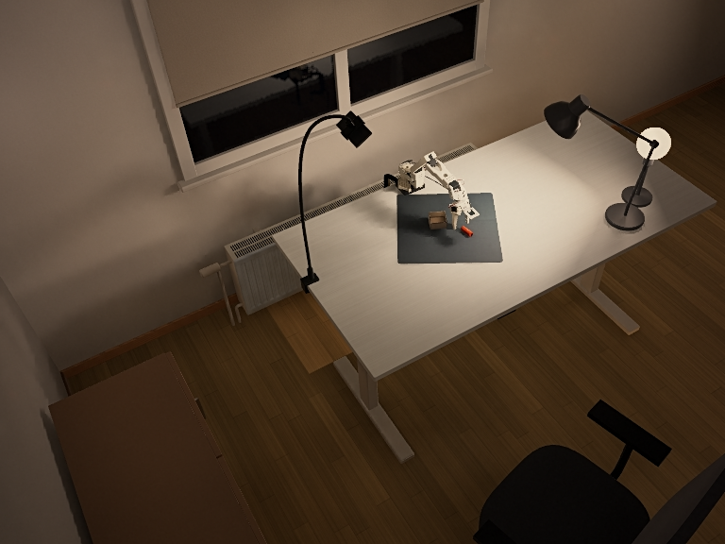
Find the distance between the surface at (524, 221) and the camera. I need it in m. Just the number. 2.81
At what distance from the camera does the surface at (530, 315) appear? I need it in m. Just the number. 3.49
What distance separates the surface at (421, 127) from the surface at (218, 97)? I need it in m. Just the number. 1.12
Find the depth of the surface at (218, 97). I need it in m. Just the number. 2.83
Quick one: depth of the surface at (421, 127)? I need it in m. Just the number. 3.54
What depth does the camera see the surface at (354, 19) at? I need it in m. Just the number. 2.90
